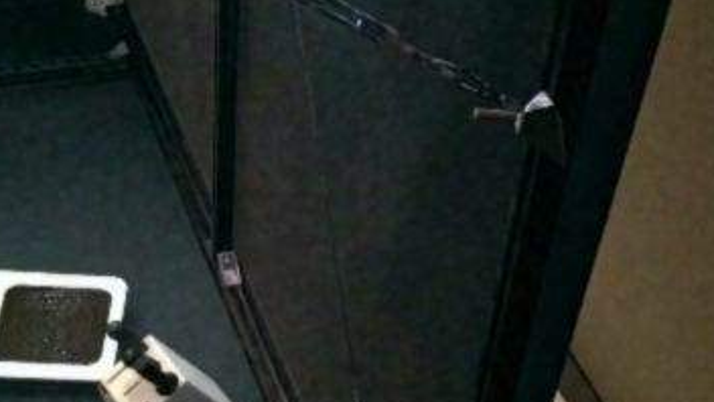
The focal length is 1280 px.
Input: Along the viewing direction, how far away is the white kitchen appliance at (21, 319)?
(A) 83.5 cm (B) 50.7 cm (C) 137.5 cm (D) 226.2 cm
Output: C
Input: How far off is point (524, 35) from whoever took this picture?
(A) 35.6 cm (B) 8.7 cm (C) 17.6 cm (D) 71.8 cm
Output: D
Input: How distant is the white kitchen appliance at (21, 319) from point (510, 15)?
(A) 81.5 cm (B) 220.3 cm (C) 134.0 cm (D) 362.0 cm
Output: A
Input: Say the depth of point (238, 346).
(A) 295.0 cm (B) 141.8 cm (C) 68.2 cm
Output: B
